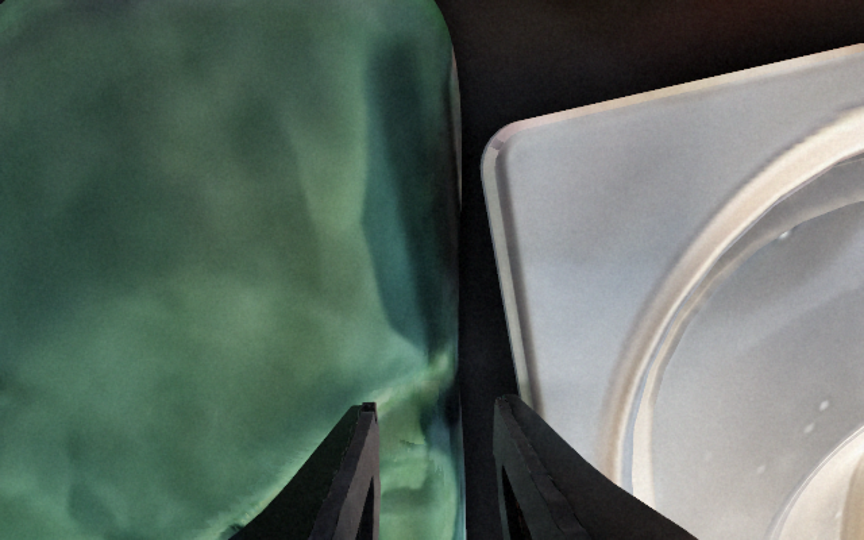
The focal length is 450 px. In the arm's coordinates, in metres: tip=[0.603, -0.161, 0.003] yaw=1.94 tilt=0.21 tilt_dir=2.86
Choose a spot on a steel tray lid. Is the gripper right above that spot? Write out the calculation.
Steel tray lid: at (597, 316)
Spot straight below the gripper: (420, 365)
Error right in the picture ≈ 0.040 m
Error up in the picture ≈ 0.017 m
Picture right, in the arm's axes = (cos(yaw), sin(yaw)) = (cos(1.94), sin(1.94)) = (-0.361, 0.933)
Picture up, in the arm's axes = (-sin(yaw), cos(yaw)) = (-0.933, -0.361)
Move = error right * picture right + error up * picture up = 0.040 * (-0.361, 0.933) + 0.017 * (-0.933, -0.361) = (-0.030, 0.031) m
Goal = tip + move = (0.603, -0.161) + (-0.030, 0.031) = (0.573, -0.130) m
Distance to move = sqrt((-0.030)^2 + 0.031^2) = 0.043 m
Lined up (within 0.02 m)? 0.043 >= 0.02, so no
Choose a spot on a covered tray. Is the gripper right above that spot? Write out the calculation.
Covered tray: at (794, 209)
Spot straight below the gripper: (420, 365)
Error right in the picture ≈ 0.091 m
Error up in the picture ≈ 0.037 m
Picture right, in the arm's axes = (cos(yaw), sin(yaw)) = (cos(1.94), sin(1.94)) = (-0.361, 0.933)
Picture up, in the arm's axes = (-sin(yaw), cos(yaw)) = (-0.933, -0.361)
Move = error right * picture right + error up * picture up = 0.091 * (-0.361, 0.933) + 0.037 * (-0.933, -0.361) = (-0.067, 0.072) m
Goal = tip + move = (0.603, -0.161) + (-0.067, 0.072) = (0.536, -0.089) m
Distance to move = sqrt((-0.067)^2 + 0.072^2) = 0.098 m
Lined up (within 0.02 m)? 0.098 >= 0.02, so no
